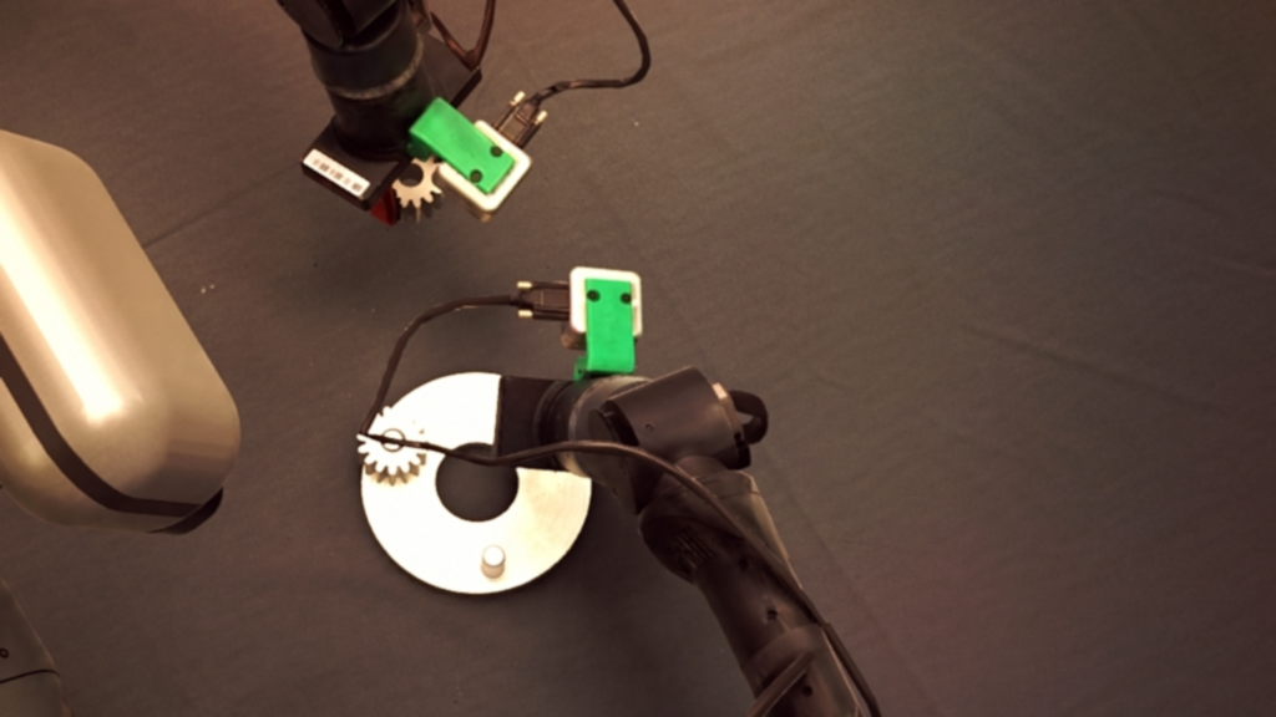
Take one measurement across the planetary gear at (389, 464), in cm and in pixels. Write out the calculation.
Physical size ≈ 3.7 cm
Edges: (359, 457), (419, 471)
Apparent size = √((419 − 359)² + (471 − 457)²) = 62 px
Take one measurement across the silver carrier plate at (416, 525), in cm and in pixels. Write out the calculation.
Physical size ≈ 12.6 cm
Edges: (365, 510), (574, 543)
Apparent size = √((574 − 365)² + (543 − 510)²) = 212 px
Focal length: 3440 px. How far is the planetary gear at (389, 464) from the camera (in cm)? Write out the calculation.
Distance from the camera = focal length × physical size / apparent size = 3440 × 3.7 / 62 = 205.3 cm
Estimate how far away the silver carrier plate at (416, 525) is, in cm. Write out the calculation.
Distance from the camera = focal length × physical size / apparent size = 3440 × 12.6 / 212 = 204.5 cm
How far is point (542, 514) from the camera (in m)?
2.057
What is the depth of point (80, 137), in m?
2.123
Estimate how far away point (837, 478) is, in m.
2.085
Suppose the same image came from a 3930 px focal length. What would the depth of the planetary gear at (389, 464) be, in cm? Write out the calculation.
Distance from the camera = focal length × physical size / apparent size = 3930 × 3.7 / 62 = 234.5 cm
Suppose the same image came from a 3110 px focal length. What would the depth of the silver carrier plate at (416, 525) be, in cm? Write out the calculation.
Distance from the camera = focal length × physical size / apparent size = 3110 × 12.6 / 212 = 184.8 cm
